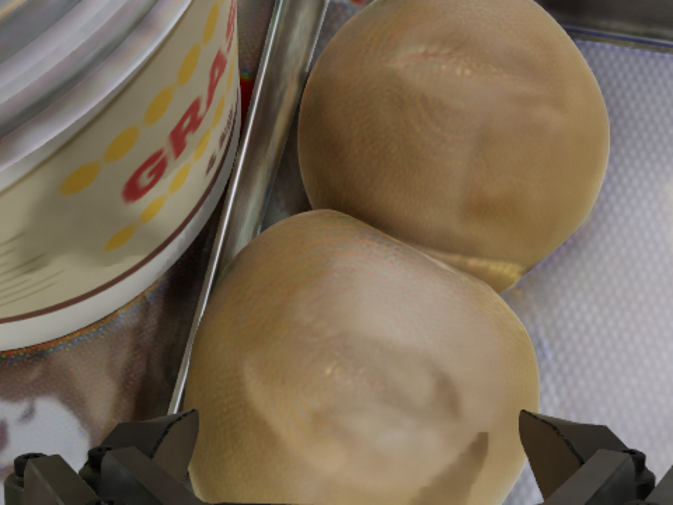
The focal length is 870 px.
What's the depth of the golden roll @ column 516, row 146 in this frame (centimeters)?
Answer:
~26.2 centimeters.
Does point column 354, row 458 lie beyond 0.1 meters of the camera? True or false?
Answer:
True.
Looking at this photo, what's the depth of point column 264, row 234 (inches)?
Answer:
~11.0 inches.
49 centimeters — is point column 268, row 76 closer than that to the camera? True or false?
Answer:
True.
